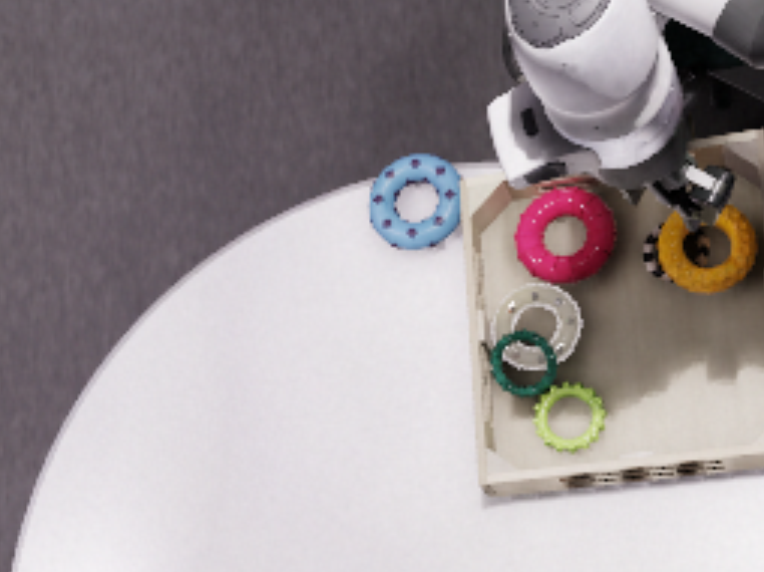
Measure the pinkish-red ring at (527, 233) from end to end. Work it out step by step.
Physical size ≈ 9.5 cm
Endpoints: (533, 276), (597, 196)
Apparent size = √((597 − 533)² + (276 − 196)²) = 102 px
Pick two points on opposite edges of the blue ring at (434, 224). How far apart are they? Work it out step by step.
Physical size ≈ 9.5 cm
Endpoints: (415, 154), (415, 249)
Apparent size = 249 − 154 = 95 px
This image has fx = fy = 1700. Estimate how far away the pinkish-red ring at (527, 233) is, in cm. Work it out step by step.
Distance = focal length × physical size ÷ apparent size = 1700 × 9.5 ÷ 102 = 158.3 cm
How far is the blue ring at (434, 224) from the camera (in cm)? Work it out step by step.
Distance = focal length × physical size ÷ apparent size = 1700 × 9.5 ÷ 95 = 170.0 cm
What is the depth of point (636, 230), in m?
1.602
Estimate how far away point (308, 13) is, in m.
2.965
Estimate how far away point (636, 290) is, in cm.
159.0
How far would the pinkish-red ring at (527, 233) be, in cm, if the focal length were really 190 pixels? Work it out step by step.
Distance = focal length × physical size ÷ apparent size = 190 × 9.5 ÷ 102 = 17.7 cm
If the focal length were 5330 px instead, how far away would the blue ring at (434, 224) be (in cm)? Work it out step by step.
Distance = focal length × physical size ÷ apparent size = 5330 × 9.5 ÷ 95 = 533.0 cm
